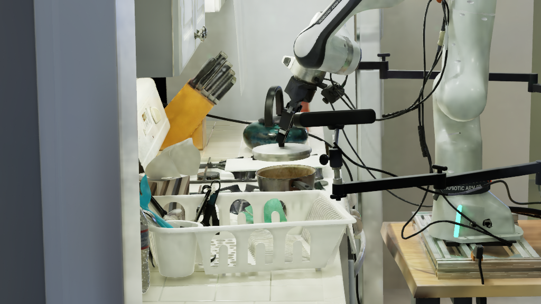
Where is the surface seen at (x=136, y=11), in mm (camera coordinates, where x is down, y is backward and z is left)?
(-268, -2557, 255)

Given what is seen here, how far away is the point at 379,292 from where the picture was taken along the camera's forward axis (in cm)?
499.8

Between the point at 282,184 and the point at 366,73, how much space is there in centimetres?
144.2

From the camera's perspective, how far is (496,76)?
3617mm

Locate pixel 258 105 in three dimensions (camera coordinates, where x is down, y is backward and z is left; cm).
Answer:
(-17.0, -487.6, 4.3)

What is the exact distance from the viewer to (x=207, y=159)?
4154mm

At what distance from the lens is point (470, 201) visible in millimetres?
3114

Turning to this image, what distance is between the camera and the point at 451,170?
3.109m

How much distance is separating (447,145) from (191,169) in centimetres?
60.9

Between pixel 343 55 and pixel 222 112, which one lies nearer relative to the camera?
pixel 343 55

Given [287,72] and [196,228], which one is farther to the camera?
[287,72]

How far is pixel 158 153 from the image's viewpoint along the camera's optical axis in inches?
166.48

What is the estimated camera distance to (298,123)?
8.444 ft

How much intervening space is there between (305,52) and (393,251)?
1.736 feet

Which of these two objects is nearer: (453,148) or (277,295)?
(277,295)

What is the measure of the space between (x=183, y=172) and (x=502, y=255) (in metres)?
0.780

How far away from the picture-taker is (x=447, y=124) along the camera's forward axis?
3.149m
